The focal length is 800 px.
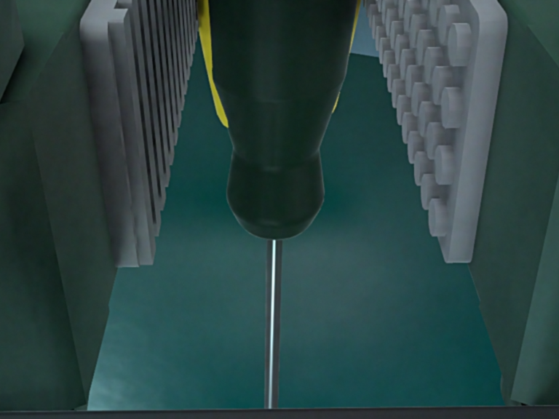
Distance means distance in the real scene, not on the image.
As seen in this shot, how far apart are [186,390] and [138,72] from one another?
20.5 cm

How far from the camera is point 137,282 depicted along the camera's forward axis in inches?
9.15

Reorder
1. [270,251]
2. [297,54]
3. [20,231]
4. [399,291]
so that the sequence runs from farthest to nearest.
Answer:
[399,291]
[270,251]
[297,54]
[20,231]

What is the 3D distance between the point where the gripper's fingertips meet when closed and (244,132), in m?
0.029

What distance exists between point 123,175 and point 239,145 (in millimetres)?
64

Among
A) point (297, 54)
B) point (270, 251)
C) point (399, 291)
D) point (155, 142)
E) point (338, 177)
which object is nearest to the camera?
point (155, 142)

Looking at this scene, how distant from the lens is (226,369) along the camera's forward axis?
252mm

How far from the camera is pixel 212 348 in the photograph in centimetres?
24.7

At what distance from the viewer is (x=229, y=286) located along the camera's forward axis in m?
0.236

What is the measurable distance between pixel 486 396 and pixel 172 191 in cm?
13.0

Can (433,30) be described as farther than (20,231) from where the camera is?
Yes

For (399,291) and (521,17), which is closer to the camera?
(521,17)

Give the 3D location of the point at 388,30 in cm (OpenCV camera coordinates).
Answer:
(1.3, -2.1, 9.2)

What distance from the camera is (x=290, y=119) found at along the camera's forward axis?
0.384ft

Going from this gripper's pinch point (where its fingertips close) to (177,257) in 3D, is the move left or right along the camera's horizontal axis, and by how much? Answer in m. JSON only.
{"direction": "left", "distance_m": 0.029}

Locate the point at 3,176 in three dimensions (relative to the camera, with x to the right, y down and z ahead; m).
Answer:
(-0.016, -0.002, 0.045)

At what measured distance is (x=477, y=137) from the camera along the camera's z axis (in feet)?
0.198

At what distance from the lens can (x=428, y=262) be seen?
0.239 m

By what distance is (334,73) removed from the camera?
115mm

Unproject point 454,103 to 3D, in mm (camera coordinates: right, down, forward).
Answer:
(13, -8, 61)

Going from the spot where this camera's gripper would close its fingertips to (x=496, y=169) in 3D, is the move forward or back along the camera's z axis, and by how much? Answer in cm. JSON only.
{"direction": "back", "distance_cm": 5.6}

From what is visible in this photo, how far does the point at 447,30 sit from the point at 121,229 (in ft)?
0.099

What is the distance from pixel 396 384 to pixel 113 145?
21.8 cm

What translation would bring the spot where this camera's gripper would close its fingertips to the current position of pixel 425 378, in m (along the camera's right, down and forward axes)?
(0.048, 0.095, 0.148)

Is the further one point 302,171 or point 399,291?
point 399,291

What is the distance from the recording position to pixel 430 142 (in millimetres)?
68
